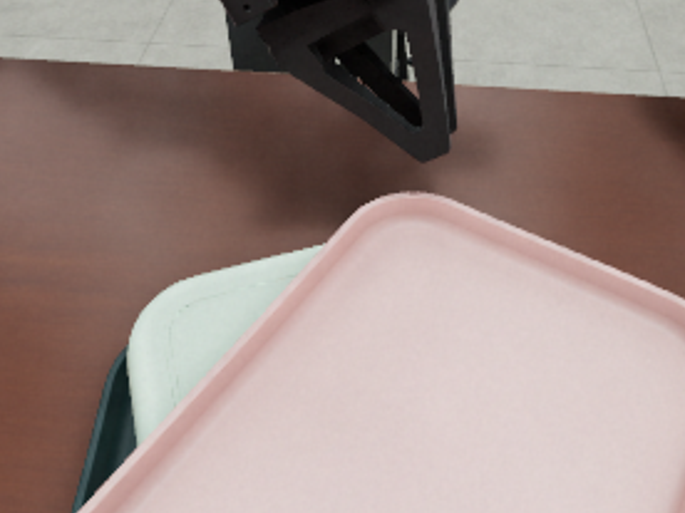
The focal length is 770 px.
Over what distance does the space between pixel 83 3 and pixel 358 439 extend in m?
1.916

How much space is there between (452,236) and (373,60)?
87 mm

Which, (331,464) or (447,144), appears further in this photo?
(447,144)

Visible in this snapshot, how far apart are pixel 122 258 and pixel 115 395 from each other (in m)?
0.086

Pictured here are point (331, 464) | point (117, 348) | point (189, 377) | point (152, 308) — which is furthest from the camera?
point (117, 348)

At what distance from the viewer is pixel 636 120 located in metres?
0.452

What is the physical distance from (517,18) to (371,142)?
1.572 m

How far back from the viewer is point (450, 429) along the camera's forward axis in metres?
0.288

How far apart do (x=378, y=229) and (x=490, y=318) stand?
67mm

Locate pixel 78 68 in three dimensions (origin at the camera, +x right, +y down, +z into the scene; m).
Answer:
(-0.170, -0.123, 0.499)

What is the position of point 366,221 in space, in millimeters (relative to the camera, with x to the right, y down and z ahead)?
(11, -16, 346)

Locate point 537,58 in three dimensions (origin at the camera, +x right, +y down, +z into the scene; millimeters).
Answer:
(459, -467, 1746)

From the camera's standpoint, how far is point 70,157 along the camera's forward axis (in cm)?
44.2

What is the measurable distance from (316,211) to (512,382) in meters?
0.153

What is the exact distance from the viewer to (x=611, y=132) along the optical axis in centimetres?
44.5

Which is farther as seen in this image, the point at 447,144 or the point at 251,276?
the point at 251,276

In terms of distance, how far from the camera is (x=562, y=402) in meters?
0.293

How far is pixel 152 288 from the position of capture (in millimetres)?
378

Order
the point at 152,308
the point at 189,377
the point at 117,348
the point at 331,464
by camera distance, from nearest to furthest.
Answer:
the point at 331,464 < the point at 189,377 < the point at 152,308 < the point at 117,348

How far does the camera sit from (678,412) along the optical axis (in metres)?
0.289

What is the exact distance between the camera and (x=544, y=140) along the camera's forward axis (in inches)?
17.41

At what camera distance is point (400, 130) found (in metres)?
0.313
